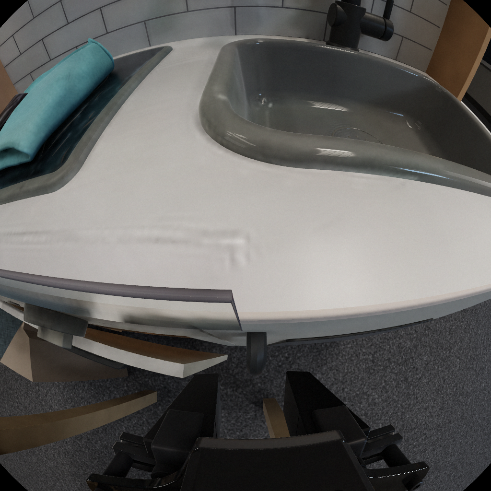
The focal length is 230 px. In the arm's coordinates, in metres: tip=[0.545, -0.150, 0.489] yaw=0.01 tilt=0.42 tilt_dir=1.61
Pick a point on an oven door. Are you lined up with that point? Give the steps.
Oven door: at (140, 357)
Going straight down, the gripper lands at: (249, 360)
Offset right in the picture ≈ -0.077 m
Offset up in the picture ≈ 0.016 m
Picture right, in the arm's axes = (cos(yaw), sin(yaw)) = (cos(0.01), sin(0.01)) = (1.000, 0.010)
Picture up, in the arm's axes = (-sin(yaw), cos(yaw)) = (-0.010, 1.000)
Move = offset right · picture right + offset up · picture up = -0.077 · (1.000, 0.010) + 0.016 · (-0.010, 1.000) = (-0.077, 0.015) m
Target = tip + move = (0.545, -0.150) + (-0.077, 0.015) = (0.468, -0.135) m
Distance to move = √((-0.077)² + 0.015²) = 0.078 m
Lined up (within 0.02 m)? 0.078 ≥ 0.02, so no
